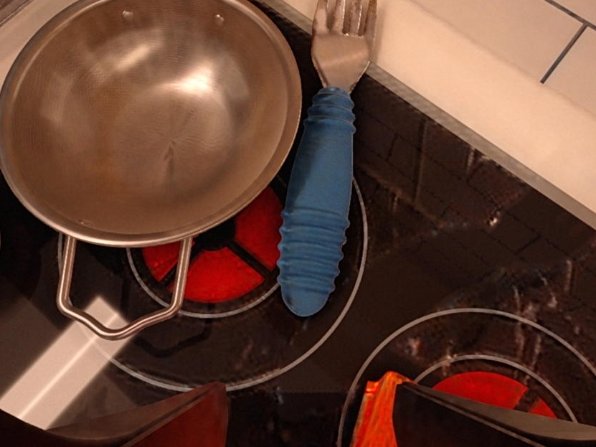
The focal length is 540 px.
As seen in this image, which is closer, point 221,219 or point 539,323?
point 221,219

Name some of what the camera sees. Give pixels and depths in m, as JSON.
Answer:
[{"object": "wok", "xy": [91, 90], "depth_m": 0.202}]

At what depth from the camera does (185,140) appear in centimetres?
20.2

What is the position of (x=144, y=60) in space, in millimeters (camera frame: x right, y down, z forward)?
(-59, -63, 207)

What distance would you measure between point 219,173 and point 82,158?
0.163ft

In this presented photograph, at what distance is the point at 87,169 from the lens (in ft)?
0.635

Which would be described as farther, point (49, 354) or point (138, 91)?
point (138, 91)

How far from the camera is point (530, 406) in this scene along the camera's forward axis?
0.568 ft

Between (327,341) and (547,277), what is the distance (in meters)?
0.078

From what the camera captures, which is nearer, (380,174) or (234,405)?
(234,405)

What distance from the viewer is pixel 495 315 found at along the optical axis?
18.2 centimetres

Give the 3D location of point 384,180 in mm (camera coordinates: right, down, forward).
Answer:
(31, -16, 197)

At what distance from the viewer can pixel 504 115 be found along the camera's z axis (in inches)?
8.29

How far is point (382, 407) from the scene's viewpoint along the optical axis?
166 mm

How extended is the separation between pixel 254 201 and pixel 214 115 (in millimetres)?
38

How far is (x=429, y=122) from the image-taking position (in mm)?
205

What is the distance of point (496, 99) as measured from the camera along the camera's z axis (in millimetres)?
213

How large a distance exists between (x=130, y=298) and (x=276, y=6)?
0.130 meters
